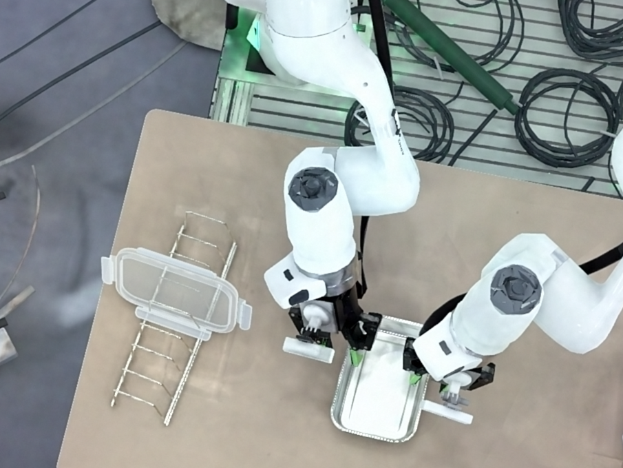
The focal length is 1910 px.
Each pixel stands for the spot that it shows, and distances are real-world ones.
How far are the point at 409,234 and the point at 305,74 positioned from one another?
19.27 inches

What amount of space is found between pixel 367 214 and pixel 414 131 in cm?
49.9

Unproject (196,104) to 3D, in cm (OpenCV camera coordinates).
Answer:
(-24.0, -27.0, 398.5)

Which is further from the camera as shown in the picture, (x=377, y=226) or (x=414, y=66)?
(x=414, y=66)

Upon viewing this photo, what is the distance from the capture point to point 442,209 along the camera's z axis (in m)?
2.951

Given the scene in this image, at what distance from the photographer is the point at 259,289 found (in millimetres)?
2916

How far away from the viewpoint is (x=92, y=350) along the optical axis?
2.891m

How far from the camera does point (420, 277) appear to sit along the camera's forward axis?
114.88 inches

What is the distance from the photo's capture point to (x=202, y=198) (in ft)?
9.723

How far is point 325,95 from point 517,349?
56.5 cm

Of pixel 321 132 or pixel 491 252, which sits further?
pixel 321 132

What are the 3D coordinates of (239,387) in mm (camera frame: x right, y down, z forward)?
(-109, 230, 2870)

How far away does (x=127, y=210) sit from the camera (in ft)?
9.709

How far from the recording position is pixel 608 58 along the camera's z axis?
316.5 cm

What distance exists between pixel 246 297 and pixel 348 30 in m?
0.559

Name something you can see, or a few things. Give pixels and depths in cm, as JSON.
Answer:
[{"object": "wire lid rack", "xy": [173, 399], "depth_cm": 284.8}]

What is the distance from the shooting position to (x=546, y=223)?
2941mm

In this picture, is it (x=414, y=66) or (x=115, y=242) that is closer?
(x=115, y=242)
